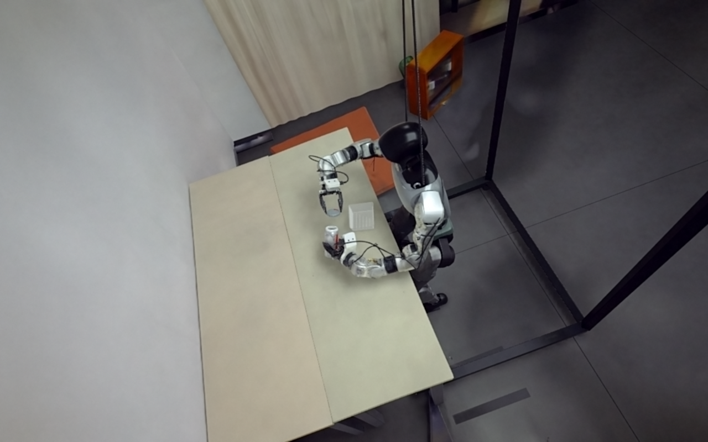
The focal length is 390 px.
Query: The clear plastic box located at [358, 216] and the surface at [192, 166]: which is further from the camera?
Result: the surface at [192, 166]
Query: The surface at [390, 8] and the surface at [490, 353]: which is further from the camera?
Result: the surface at [390, 8]
Query: The surface at [158, 314] and the surface at [267, 137]: which is further from the camera?
Result: the surface at [267, 137]
